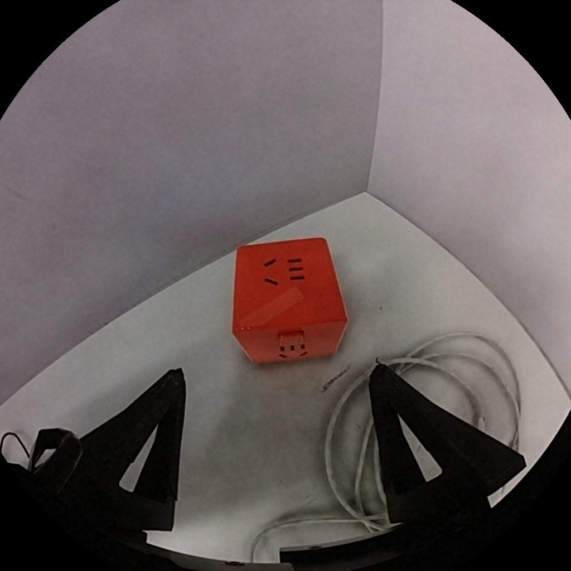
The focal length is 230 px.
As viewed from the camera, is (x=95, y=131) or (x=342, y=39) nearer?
(x=95, y=131)

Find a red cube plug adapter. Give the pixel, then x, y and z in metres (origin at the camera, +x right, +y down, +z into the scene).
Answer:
(290, 320), at (0.002, 0.017, 0.109)

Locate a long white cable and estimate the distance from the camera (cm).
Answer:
[364,519], 7.8 cm

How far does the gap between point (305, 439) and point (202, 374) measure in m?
0.087

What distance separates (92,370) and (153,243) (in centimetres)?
13.9

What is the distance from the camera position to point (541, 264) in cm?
12.0

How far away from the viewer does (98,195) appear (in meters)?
0.118

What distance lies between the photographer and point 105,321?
188 mm

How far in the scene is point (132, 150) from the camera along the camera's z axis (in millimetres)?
114

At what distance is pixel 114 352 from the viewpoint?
0.537 feet

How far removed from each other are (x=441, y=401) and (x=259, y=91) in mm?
276

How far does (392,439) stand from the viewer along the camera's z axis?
0.251 feet

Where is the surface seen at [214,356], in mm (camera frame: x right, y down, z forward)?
(-54, 54, 161)

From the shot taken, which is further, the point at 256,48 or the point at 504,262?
the point at 504,262

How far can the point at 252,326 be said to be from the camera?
0.108m

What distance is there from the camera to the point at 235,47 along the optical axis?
96 mm

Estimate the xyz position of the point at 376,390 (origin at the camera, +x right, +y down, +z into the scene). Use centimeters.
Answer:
(4.3, 4.9, 9.2)

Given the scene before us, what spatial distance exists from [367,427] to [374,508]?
6.2 centimetres
